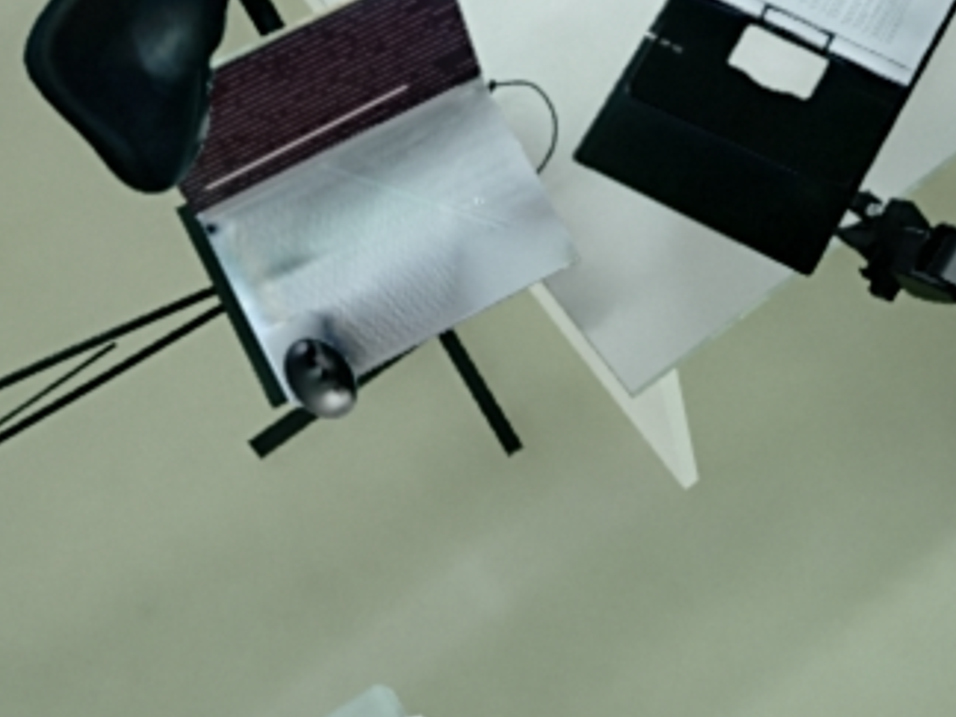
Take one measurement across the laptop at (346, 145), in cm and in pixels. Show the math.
Actual size: about 37.6 cm
Edge pixels: (287, 26), (440, 333)
Size in pixels = sqrt((440 - 287)^2 + (333 - 26)^2) = 343 px
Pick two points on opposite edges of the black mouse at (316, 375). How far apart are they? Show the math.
Actual size: about 9.4 cm
Edge pixels: (289, 348), (350, 409)
Size in pixels = sqrt((350 - 289)^2 + (409 - 348)^2) = 86 px
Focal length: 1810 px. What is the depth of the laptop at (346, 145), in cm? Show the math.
Depth = focal length * actual size / size in pixels = 1810 * 37.6 / 343 = 198.4 cm
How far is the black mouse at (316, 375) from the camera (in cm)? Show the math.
Depth = focal length * actual size / size in pixels = 1810 * 9.4 / 86 = 197.8 cm
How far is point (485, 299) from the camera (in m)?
1.988
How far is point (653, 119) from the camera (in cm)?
219.7
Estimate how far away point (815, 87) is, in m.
2.207
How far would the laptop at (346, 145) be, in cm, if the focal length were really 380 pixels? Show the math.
Depth = focal length * actual size / size in pixels = 380 * 37.6 / 343 = 41.7 cm
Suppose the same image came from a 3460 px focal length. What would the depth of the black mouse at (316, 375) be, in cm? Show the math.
Depth = focal length * actual size / size in pixels = 3460 * 9.4 / 86 = 378.2 cm
